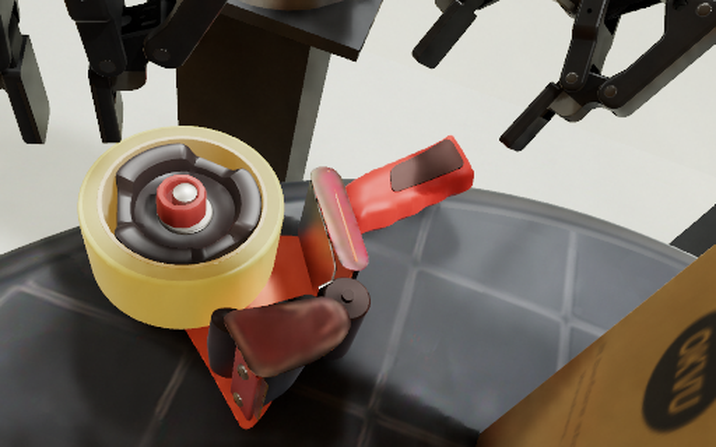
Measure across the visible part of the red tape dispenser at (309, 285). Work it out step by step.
Real span: about 18.1 cm
Edge pixels: (222, 395), (419, 149)
Span in pixels = sqrt((419 - 222)^2 + (395 - 149)^2) = 315 px
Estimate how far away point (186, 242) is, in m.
0.297
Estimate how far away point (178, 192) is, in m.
0.291
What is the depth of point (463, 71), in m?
1.605
